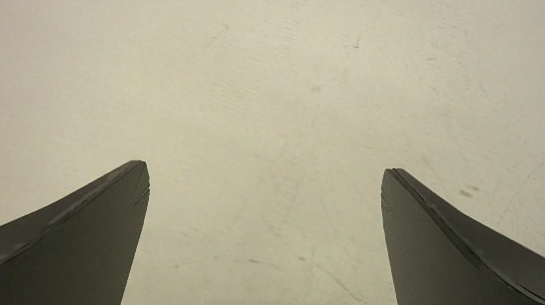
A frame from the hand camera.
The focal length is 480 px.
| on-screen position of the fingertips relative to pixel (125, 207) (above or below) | above |
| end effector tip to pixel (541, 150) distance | 280 millimeters |
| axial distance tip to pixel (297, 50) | 169 millimeters |
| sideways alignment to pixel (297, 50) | right: 10 millimeters |
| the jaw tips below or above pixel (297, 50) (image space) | below |
